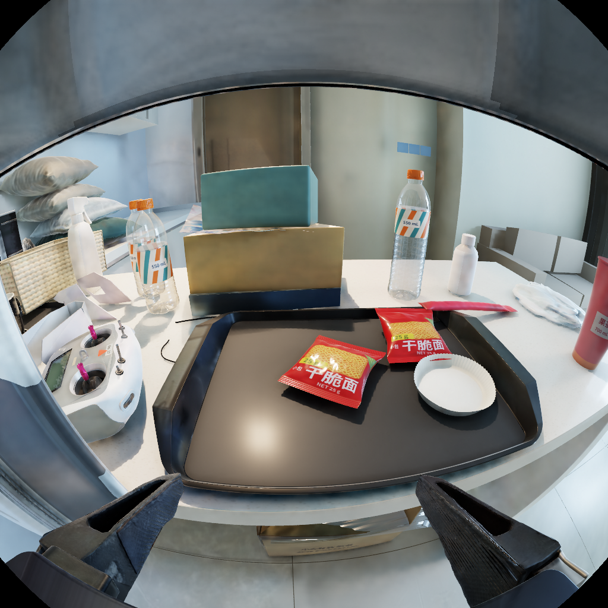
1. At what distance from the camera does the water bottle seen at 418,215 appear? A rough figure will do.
About 0.42 m
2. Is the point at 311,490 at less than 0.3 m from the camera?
Yep
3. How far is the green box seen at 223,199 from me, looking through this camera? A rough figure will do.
About 0.45 m
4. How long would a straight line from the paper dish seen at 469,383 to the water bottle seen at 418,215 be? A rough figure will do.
About 0.28 m
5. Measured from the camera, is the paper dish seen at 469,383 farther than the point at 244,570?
Nope
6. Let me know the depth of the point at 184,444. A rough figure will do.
About 0.22 m
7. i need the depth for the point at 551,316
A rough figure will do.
About 0.41 m
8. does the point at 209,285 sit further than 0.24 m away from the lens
Yep
